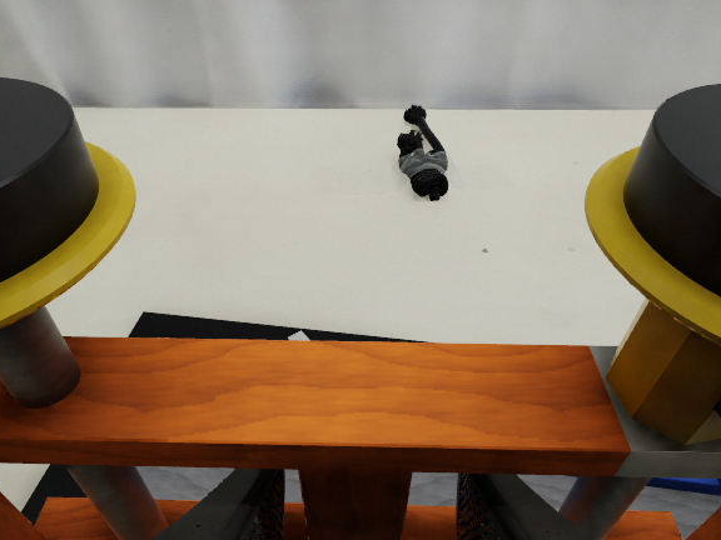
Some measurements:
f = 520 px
Could you estimate how far the spot at pixel (24, 78) is from the camera?
About 44.2 centimeters
what's the real distance the spot at pixel (342, 115) to the spot at pixel (551, 406)
About 39.9 centimeters
Need depth of the spot at pixel (227, 191) from the camera.
About 35.9 centimeters
What is the depth value of the spot at pixel (551, 406)?
About 8.2 centimeters
